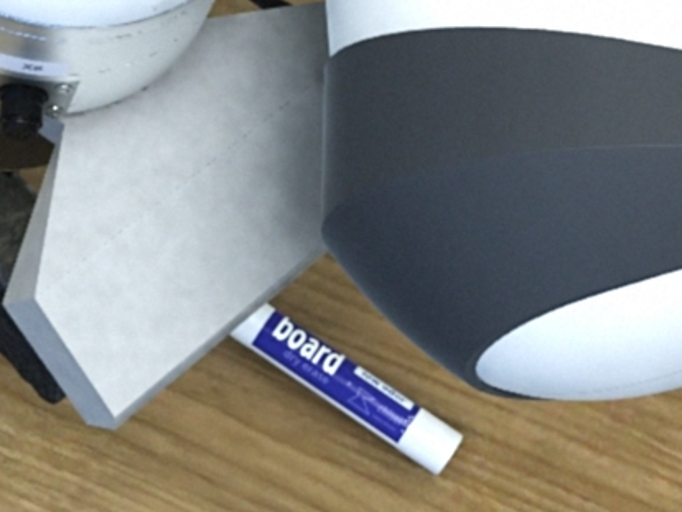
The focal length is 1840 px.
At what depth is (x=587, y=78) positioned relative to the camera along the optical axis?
28.6 centimetres

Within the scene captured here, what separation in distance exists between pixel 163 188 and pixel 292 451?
0.935ft

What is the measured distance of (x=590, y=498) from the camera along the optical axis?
2.286ft

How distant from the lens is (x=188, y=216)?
0.411 m

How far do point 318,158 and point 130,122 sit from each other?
0.148ft

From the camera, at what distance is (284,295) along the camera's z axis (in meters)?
0.706

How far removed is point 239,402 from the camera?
2.242 feet

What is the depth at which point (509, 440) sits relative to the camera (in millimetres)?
700

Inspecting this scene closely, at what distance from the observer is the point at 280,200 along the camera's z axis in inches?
16.66

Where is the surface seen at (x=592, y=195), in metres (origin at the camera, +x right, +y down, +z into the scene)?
(0.038, -0.009, 0.285)

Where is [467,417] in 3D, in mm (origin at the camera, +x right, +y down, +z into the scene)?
(47, 61, 700)

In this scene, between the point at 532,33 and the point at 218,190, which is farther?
the point at 218,190

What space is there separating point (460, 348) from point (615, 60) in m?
0.058

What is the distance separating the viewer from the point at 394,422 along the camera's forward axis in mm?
675

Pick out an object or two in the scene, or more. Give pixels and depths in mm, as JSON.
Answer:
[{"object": "blue marker", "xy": [326, 374], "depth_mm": 678}]

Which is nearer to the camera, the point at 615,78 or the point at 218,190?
the point at 615,78
